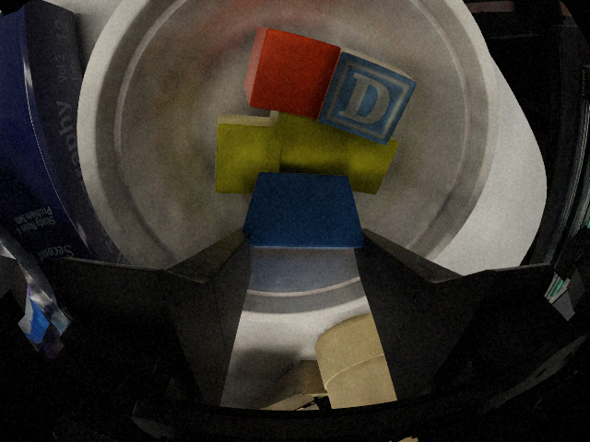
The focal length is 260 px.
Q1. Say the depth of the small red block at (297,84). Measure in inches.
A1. Roughly 3.3 inches.

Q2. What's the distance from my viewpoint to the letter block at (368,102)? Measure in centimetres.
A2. Roughly 8.5 centimetres.

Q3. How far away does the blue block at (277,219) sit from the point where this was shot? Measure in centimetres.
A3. Roughly 9.7 centimetres.

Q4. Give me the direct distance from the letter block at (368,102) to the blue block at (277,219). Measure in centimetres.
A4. Roughly 5.5 centimetres.

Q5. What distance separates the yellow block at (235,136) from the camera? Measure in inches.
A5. Roughly 3.7 inches.

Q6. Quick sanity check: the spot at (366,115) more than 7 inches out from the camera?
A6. No.

